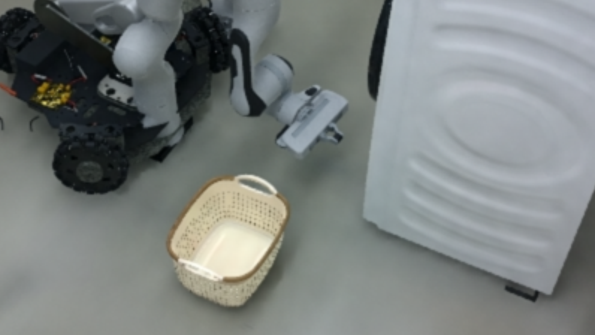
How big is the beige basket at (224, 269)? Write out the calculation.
True size ≈ 31.9 cm
Edge pixels: (194, 292), (262, 179)
Size in the image = √((262 − 194)² + (292 − 179)²) = 132 px
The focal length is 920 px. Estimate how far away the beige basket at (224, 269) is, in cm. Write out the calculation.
Distance = focal length × true size ÷ size in the image = 920 × 31.9 ÷ 132 = 222.3 cm
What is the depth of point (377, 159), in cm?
213.3
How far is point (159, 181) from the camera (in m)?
2.449
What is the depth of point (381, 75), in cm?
195.4
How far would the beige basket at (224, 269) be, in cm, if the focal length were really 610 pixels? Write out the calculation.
Distance = focal length × true size ÷ size in the image = 610 × 31.9 ÷ 132 = 147.4 cm
